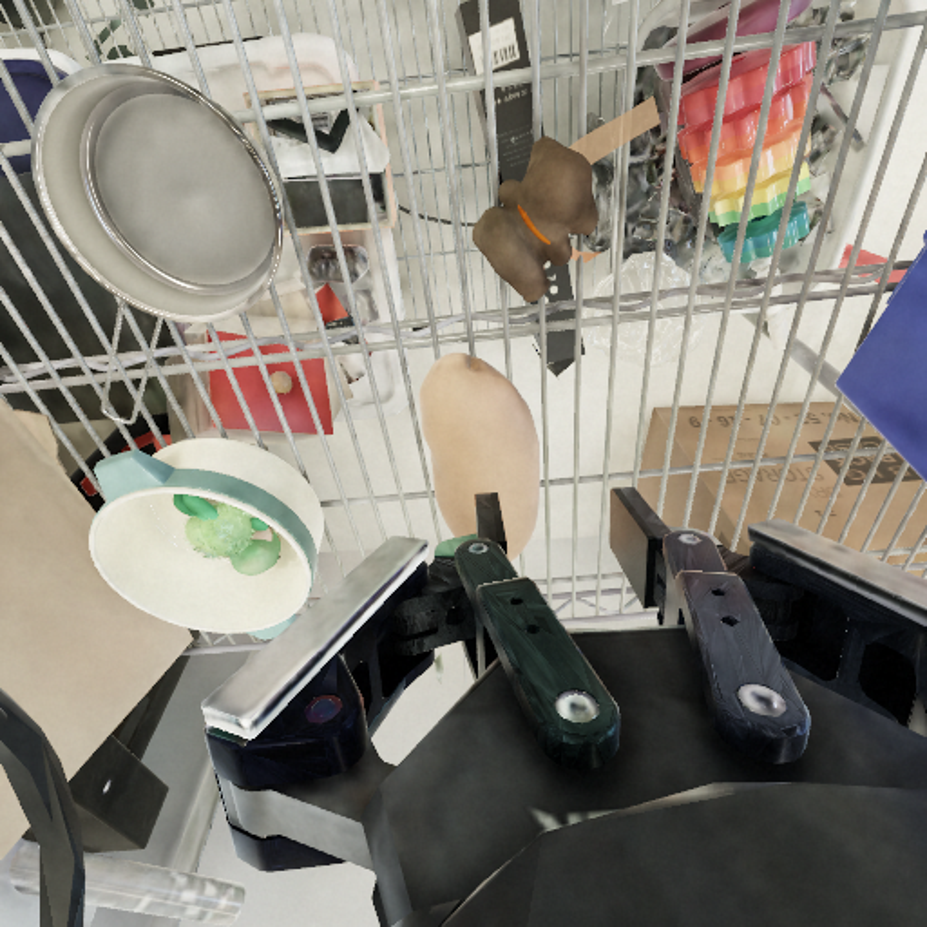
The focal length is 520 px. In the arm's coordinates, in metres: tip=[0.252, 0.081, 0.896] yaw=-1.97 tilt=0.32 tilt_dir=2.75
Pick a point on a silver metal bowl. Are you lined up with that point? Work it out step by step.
Silver metal bowl: at (160, 236)
Spot straight below the gripper: (474, 162)
Gap right in the picture: about -0.172 m
Gap up in the picture: about 0.064 m (measured in the arm's xy plane; from this camera angle, the point appears below the landing spot)
Picture right, in the arm's axes = (cos(yaw), sin(yaw)) = (cos(-1.97), sin(-1.97)) = (-0.389, -0.921)
Picture up, in the arm's axes = (-sin(yaw), cos(yaw)) = (0.921, -0.389)
Move = gap right * picture right + gap up * picture up = -0.172 * (-0.389, -0.921) + 0.064 * (0.921, -0.389) = (0.126, 0.134) m
Goal = tip + move = (0.252, 0.081) + (0.126, 0.134) = (0.378, 0.215) m
Length of the move = sqrt(0.126^2 + 0.134^2) = 0.184 m
Lined up (within 0.02 m)? 0.184 >= 0.02, so no
